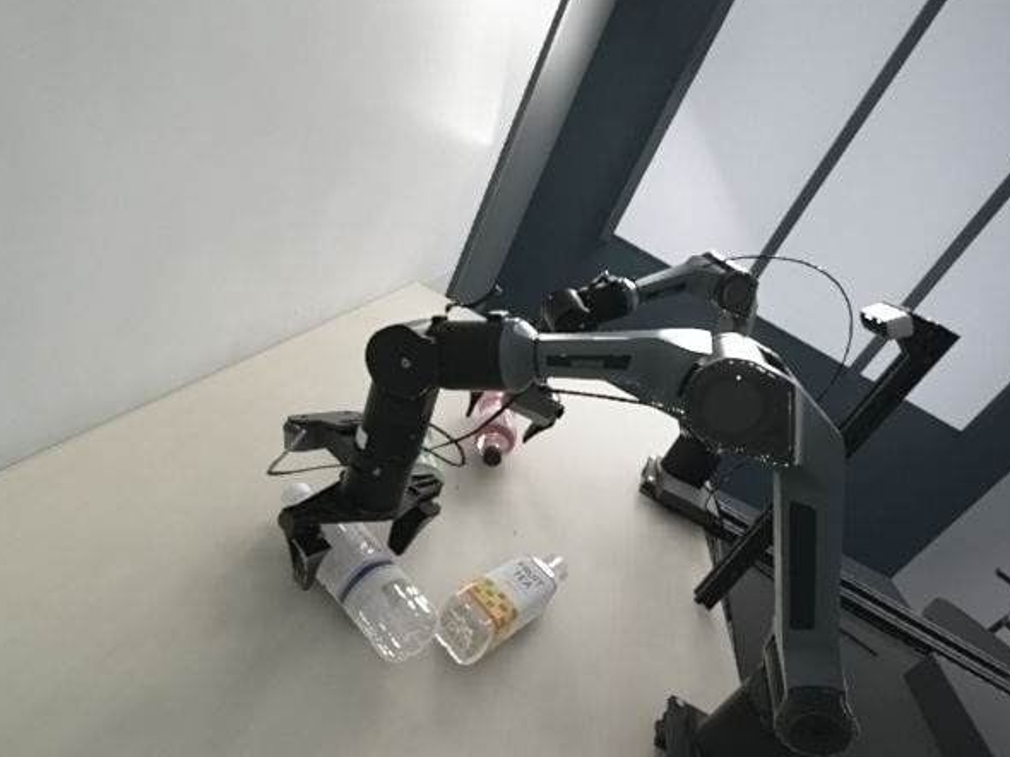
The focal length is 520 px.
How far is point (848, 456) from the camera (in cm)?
67.5
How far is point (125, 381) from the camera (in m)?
0.568
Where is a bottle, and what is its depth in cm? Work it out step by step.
Pixel: (493, 602)
Endpoints: (479, 578), (517, 630)
Size in the image = √((517 − 479)² + (630 − 578)²) = 64 px
True size ≈ 7.1 cm
Depth = focal length × true size ÷ size in the image = 520 × 7.1 ÷ 64 = 57.7 cm
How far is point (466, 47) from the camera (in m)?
1.003
